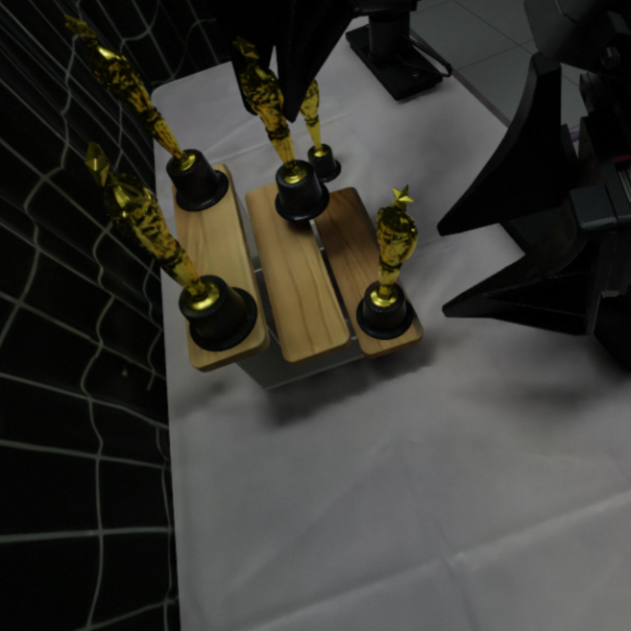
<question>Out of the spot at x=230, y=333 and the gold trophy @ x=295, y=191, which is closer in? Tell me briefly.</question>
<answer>The spot at x=230, y=333 is the nearer one.</answer>
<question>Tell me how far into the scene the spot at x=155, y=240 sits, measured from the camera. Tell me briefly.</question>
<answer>Its depth is about 177 mm.</answer>
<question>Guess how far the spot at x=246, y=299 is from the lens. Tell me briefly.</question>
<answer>The spot at x=246, y=299 sits about 268 mm away.</answer>
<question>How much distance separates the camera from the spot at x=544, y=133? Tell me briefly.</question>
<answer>Depth: 195 mm.</answer>
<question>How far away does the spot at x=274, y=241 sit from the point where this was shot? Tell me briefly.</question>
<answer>Approximately 348 mm.</answer>
